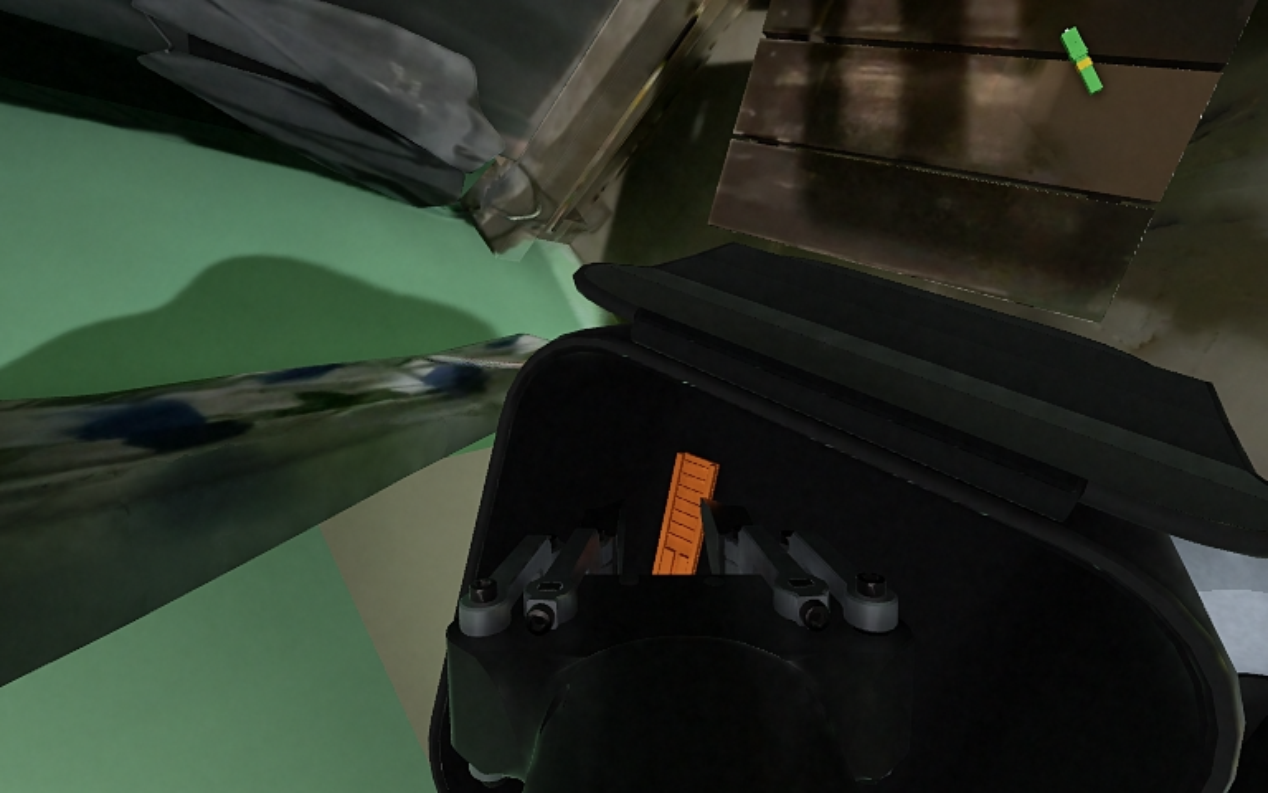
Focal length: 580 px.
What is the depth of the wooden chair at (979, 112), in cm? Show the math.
Physical size ≈ 34.2 cm
Endpoints: (754, 55), (1178, 162)
Size in pixels = √((1178 − 754)² + (162 − 55)²) = 437 px
Distance = focal length × physical size ÷ size in pixels = 580 × 34.2 ÷ 437 = 45.4 cm
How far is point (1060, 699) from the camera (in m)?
0.161
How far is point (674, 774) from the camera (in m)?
0.062
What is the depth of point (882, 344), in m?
0.173
